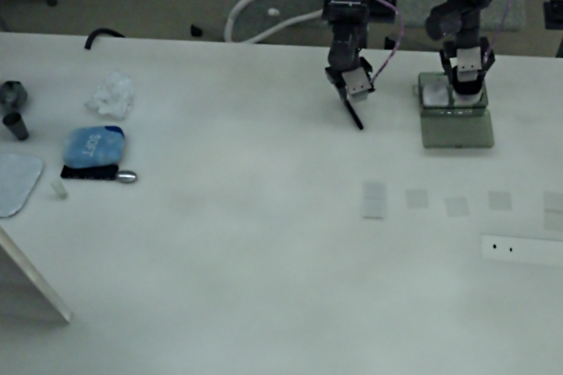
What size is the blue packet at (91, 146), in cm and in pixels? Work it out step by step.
Real size ≈ 14.8 cm
Edges: (63, 149), (123, 143)
Size in pixels = √((123 - 63)² + (149 - 143)²) = 60 px
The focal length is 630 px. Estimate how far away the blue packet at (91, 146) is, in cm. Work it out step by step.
Distance = focal length × real size / size in pixels = 630 × 14.8 / 60 = 155.4 cm
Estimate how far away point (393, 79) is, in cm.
167.0
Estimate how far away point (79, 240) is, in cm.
146.5
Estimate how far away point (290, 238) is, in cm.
142.2
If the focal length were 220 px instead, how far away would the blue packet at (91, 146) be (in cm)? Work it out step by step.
Distance = focal length × real size / size in pixels = 220 × 14.8 / 60 = 54.3 cm
